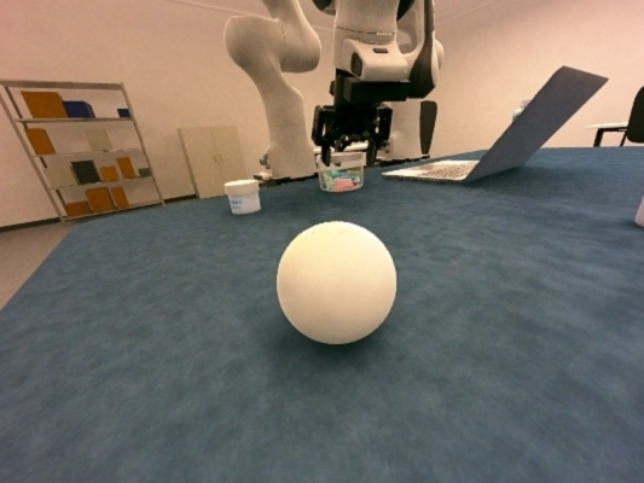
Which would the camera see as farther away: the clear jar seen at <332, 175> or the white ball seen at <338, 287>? The clear jar
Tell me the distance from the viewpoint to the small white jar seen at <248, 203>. 43.1 cm
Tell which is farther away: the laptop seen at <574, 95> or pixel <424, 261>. The laptop seen at <574, 95>
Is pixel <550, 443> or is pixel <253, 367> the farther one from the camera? Pixel <253, 367>
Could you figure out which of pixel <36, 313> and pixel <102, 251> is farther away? Pixel <102, 251>
